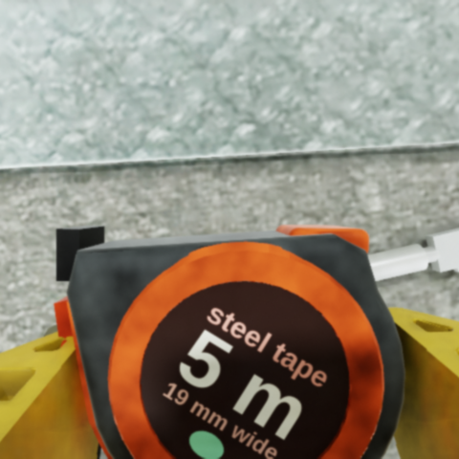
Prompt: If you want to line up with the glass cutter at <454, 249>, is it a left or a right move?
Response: right

